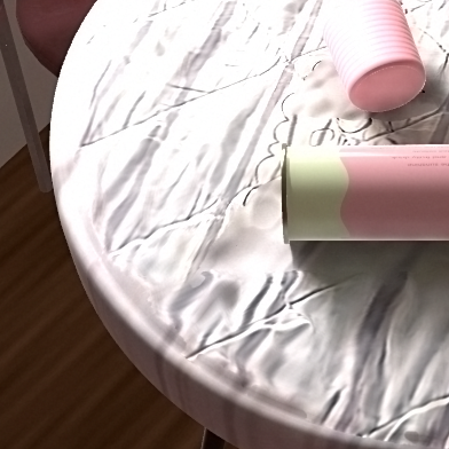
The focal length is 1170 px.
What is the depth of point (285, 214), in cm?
75.2
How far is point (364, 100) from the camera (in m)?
0.844
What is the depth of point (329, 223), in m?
0.753
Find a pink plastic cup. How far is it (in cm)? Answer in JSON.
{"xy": [383, 50], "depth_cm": 82.2}
